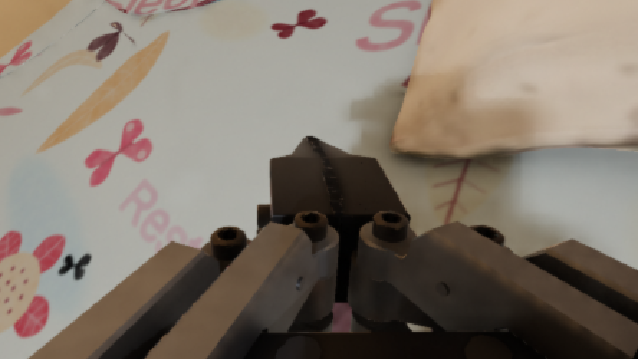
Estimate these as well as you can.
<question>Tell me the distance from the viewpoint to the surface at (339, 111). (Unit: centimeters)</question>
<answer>41.3</answer>
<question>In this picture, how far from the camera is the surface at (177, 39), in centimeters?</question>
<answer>56.1</answer>
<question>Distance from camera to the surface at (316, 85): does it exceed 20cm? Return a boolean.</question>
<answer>true</answer>
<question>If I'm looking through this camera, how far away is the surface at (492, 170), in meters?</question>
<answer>0.339</answer>
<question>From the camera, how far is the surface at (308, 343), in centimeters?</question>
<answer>4.7</answer>
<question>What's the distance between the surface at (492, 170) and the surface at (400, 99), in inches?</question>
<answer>4.1</answer>
